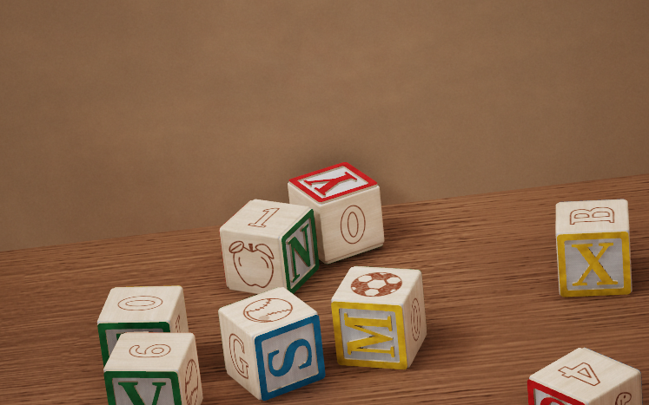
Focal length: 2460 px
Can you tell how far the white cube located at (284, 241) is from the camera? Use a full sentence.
The white cube located at (284, 241) lies at roughly 101.4cm from the camera.
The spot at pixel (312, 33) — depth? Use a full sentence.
The spot at pixel (312, 33) lies at roughly 105.8cm from the camera.
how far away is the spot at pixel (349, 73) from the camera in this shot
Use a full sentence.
The z-distance from the camera to the spot at pixel (349, 73) is 106.7cm.
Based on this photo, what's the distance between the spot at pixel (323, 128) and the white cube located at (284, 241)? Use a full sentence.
Going straight from the spot at pixel (323, 128) to the white cube located at (284, 241) covers 8.1cm.
